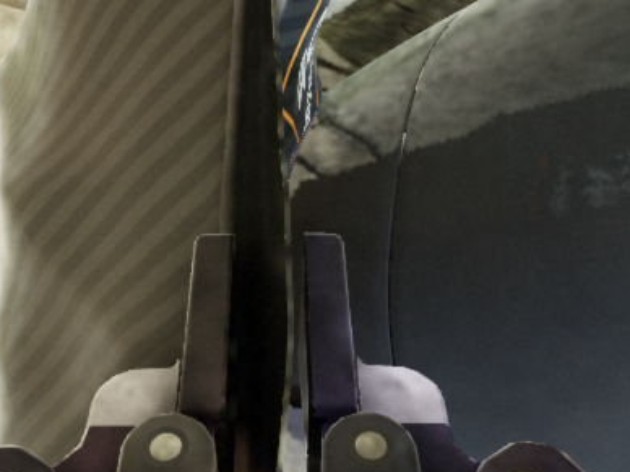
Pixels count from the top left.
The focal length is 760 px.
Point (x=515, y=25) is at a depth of 11.1 inches.
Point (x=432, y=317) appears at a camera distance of 11.0 inches.
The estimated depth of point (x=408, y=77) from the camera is 13.2 inches.
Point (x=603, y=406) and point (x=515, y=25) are 5.5 inches apart.
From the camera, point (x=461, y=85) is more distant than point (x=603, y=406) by 2.8 inches.
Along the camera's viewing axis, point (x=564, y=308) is 9.1 inches out.
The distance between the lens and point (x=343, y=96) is 15.4 inches.
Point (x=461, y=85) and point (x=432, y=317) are 3.6 inches apart.
